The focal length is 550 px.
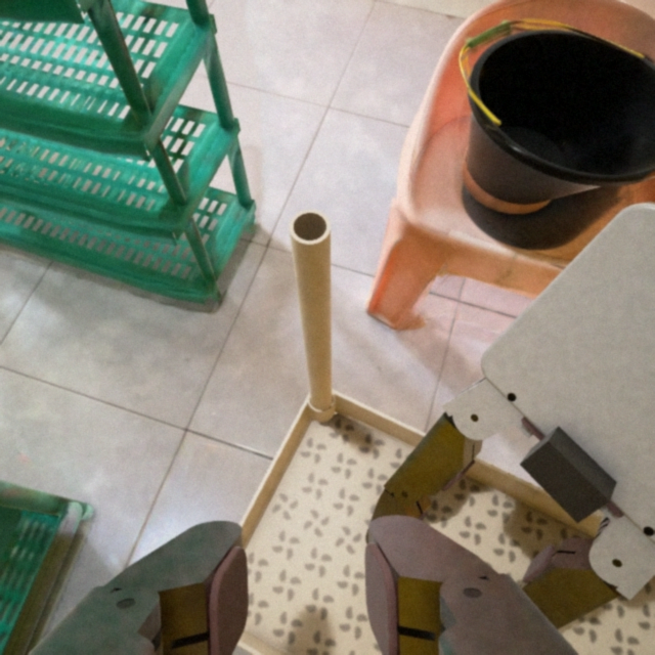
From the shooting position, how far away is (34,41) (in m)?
0.79

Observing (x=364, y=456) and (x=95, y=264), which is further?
(x=95, y=264)

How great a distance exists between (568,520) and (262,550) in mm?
239

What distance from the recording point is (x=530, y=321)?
0.30 metres

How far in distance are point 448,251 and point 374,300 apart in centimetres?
22.5

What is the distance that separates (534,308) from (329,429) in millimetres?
221

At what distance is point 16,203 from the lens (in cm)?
87.3

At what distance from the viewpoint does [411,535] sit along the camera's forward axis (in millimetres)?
190

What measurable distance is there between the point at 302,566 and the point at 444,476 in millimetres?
144

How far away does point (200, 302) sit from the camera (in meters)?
1.05

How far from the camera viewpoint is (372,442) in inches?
18.12

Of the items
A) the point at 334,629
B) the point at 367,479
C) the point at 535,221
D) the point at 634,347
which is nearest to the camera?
the point at 634,347

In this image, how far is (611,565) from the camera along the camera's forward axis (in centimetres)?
30.6

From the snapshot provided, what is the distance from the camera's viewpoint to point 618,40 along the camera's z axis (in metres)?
0.80

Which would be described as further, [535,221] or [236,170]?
[236,170]

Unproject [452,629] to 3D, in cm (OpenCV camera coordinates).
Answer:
(3.0, 7.3, 13.2)

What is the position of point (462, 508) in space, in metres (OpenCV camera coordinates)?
(0.107, 0.143, 0.438)
